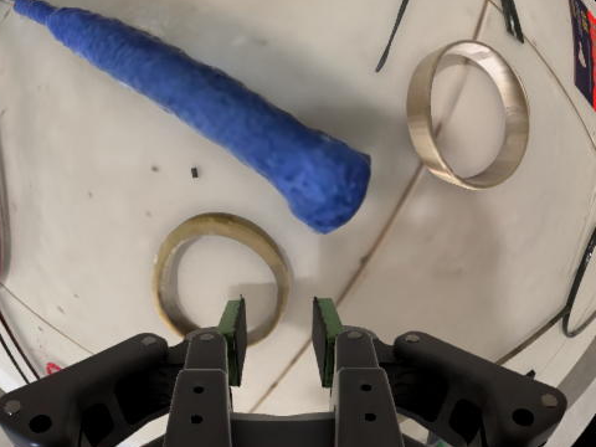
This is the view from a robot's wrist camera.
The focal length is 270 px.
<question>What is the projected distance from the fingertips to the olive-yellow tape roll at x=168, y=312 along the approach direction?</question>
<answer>2.6 cm</answer>
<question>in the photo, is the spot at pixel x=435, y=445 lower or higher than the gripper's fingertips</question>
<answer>Lower</answer>
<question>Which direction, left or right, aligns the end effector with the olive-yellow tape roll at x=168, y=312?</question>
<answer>Left</answer>
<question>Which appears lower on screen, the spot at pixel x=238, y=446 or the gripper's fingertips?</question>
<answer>The spot at pixel x=238, y=446</answer>
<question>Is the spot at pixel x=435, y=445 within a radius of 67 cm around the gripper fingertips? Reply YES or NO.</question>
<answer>YES</answer>
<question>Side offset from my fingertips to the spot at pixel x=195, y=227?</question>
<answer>4.4 cm to the left</answer>
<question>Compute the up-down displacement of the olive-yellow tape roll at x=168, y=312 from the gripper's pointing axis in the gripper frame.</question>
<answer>1.3 cm down</answer>
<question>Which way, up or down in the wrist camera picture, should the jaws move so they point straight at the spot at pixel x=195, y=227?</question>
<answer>Up</answer>
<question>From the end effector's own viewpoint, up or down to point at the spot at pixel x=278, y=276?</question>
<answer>Up</answer>
